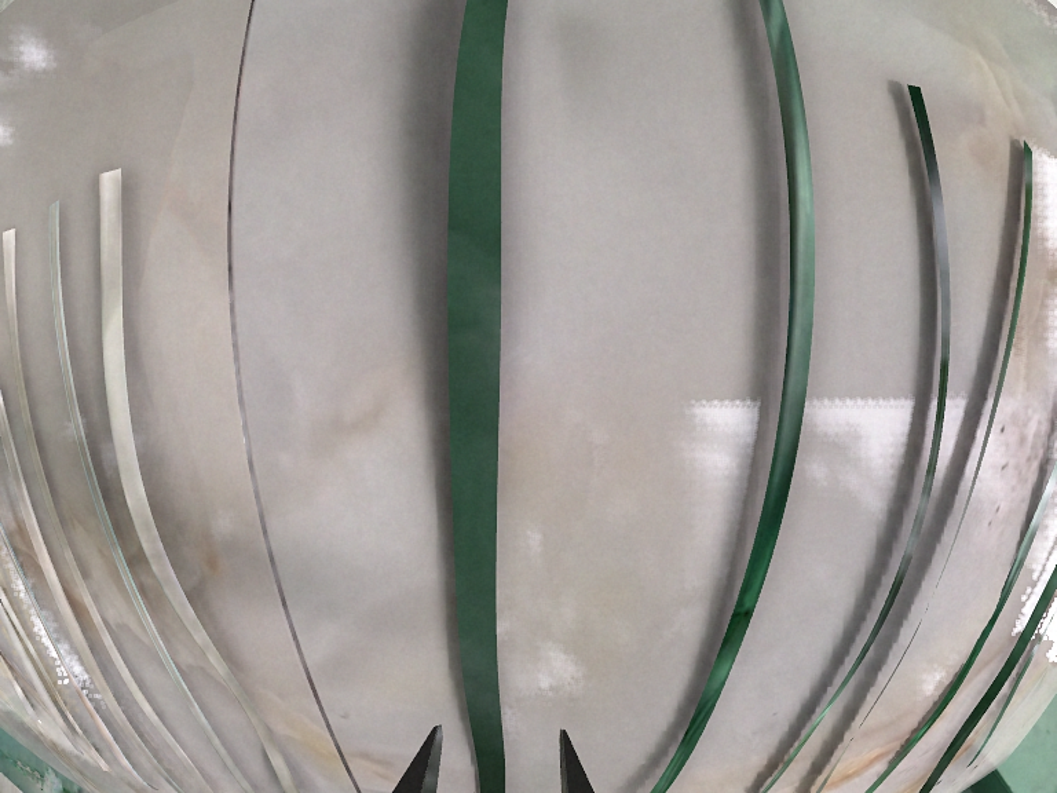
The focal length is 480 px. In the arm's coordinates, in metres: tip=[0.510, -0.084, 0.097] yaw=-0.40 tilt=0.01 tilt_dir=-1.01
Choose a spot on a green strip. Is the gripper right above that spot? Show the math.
Green strip: pixel (792, 130)
Going straight down, the gripper lands at: (504, 642)
Offset right in the image ≈ 0.070 m
Offset up in the image ≈ 0.140 m
Image right, in the arm's axes = (cos(yaw), sin(yaw)) = (cos(-0.40), sin(-0.40)) = (0.921, -0.389)
Image up, in the arm's axes = (-sin(yaw), cos(yaw)) = (0.389, 0.921)
Move = offset right · image right + offset up · image up = 0.070 · (0.921, -0.389) + 0.140 · (0.389, 0.921) = (0.119, 0.102) m
Target = tip + move = (0.510, -0.084) + (0.119, 0.102) = (0.629, 0.018) m
Distance to move = √(0.119² + 0.102²) = 0.157 m
Lined up (within 0.02 m)? 0.157 ≥ 0.02, so no
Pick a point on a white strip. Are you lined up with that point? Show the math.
White strip: pixel (108, 265)
Going straight down, the gripper lands at: (504, 642)
Offset right in the image ≈ -0.110 m
Offset up in the image ≈ 0.114 m
Image right, in the arm's axes = (cos(yaw), sin(yaw)) = (cos(-0.40), sin(-0.40)) = (0.921, -0.389)
Image up, in the arm's axes = (-sin(yaw), cos(yaw)) = (0.389, 0.921)
Move = offset right · image right + offset up · image up = -0.110 · (0.921, -0.389) + 0.114 · (0.389, 0.921) = (-0.057, 0.148) m
Target = tip + move = (0.510, -0.084) + (-0.057, 0.148) = (0.453, 0.064) m
Distance to move = √((-0.057)² + 0.148²) = 0.159 m
Lined up (within 0.02 m)? 0.159 ≥ 0.02, so no
